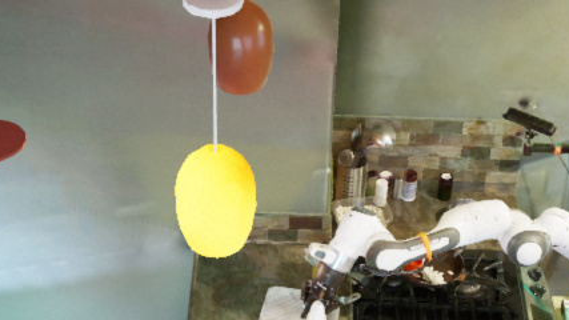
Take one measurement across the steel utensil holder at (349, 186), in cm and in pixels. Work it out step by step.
Actual size ≈ 9.4 cm
Opposite edges: (337, 175), (366, 177)
Size in pixels = √((366 − 337)² + (177 − 175)²) = 29 px
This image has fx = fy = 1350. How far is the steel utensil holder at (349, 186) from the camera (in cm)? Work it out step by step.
Distance from the camera = focal length × actual size ÷ size in pixels = 1350 × 9.4 ÷ 29 = 437.6 cm
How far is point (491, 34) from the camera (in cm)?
416.4
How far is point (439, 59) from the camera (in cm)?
423.1
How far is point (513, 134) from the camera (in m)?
4.39
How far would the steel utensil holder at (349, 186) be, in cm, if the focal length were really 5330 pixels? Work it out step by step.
Distance from the camera = focal length × actual size ÷ size in pixels = 5330 × 9.4 ÷ 29 = 1727.7 cm
